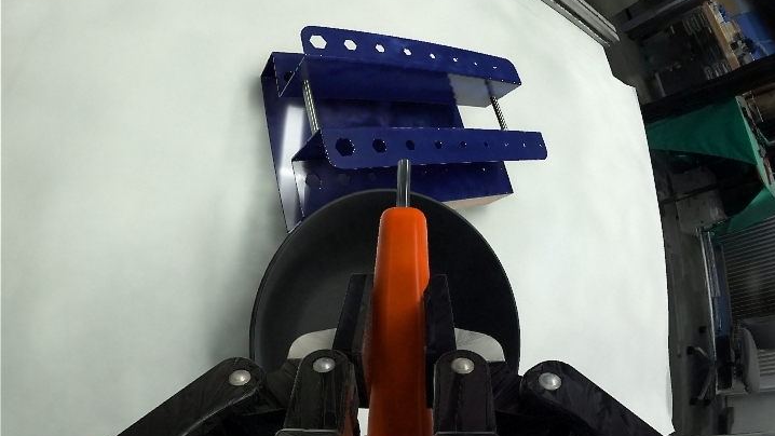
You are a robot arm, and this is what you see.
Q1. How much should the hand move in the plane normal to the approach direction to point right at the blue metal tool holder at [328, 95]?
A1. left 5.3 cm, up 4.3 cm

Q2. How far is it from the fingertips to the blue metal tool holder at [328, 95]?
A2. 18.2 cm

